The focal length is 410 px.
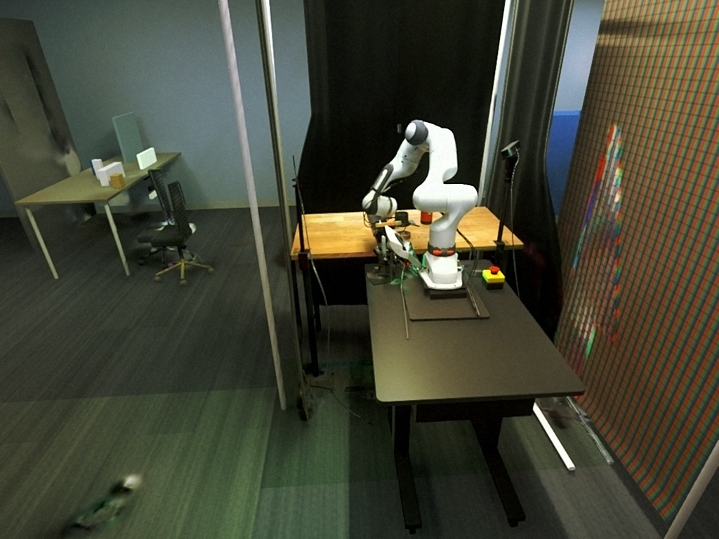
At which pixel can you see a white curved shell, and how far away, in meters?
(400, 248), 1.751 meters

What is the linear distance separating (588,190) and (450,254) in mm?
843

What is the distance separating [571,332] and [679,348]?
68.3 cm

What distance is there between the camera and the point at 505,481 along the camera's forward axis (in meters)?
1.768

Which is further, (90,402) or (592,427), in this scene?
(90,402)

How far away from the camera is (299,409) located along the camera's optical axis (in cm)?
229.0

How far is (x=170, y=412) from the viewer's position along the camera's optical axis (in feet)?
7.529

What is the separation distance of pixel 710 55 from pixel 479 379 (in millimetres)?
1274

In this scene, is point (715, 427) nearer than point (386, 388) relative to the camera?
No

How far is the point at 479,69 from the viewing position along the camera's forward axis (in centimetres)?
249.4

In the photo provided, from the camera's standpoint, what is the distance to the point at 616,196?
5.855ft

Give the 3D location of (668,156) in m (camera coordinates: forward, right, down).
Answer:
(1.498, 1.130, -0.415)

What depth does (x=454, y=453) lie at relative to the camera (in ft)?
6.617

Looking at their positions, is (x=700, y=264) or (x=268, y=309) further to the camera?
(x=268, y=309)

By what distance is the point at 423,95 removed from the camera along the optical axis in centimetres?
256.2

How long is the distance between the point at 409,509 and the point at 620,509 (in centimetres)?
91.9

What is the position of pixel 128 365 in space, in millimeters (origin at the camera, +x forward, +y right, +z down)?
(2659, -1499, 623)

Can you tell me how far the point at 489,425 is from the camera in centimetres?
185.3
